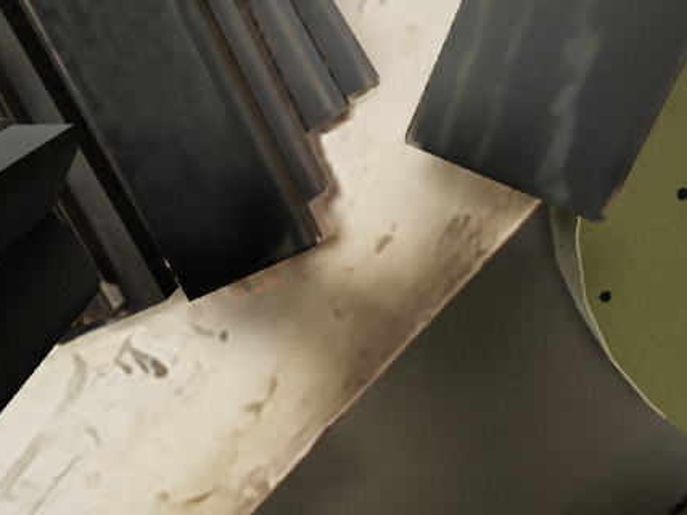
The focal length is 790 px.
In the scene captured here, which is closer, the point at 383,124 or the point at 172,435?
the point at 383,124

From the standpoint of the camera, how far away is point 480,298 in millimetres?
1211

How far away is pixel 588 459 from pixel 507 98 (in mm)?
1215

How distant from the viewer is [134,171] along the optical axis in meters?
0.25

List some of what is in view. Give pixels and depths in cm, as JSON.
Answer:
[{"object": "dark board", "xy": [195, 171], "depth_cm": 25.1}]

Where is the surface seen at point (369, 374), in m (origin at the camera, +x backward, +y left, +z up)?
(-0.350, -0.011, -0.052)

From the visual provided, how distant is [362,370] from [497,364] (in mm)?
927

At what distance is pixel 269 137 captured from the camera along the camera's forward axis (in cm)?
25.4

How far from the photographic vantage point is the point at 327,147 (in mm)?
323

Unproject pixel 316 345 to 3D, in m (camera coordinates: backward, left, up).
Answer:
(-0.348, 0.012, -0.039)

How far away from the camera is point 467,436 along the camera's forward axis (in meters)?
1.28

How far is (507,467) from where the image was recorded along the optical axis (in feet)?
4.22

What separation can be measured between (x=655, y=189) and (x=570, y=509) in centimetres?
70.3

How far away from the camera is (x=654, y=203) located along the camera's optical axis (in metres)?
0.80

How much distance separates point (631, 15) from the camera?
0.16 m

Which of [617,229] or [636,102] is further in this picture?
[617,229]

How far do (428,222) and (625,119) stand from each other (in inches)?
6.41

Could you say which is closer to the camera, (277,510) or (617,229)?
(617,229)
